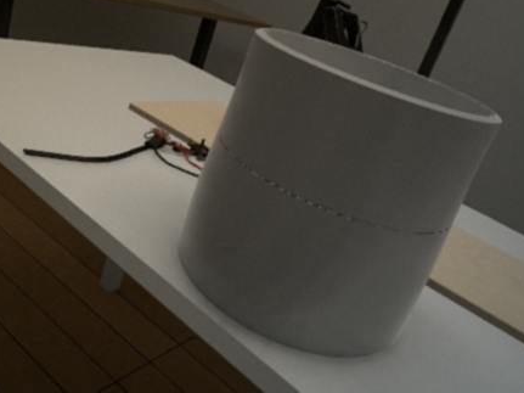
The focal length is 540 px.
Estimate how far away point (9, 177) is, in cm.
208.1
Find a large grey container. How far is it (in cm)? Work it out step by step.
Pixel: (339, 267)
Endpoints: (207, 154), (443, 245)
Apparent span = sqrt((443 - 207)^2 + (245 - 154)^2) = 253 px
Real span ≈ 22.6 cm
Distance from the camera = focal length * real span / apparent span = 540 * 22.6 / 253 = 48.2 cm
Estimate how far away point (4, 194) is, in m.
1.958
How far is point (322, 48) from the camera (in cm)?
60.5
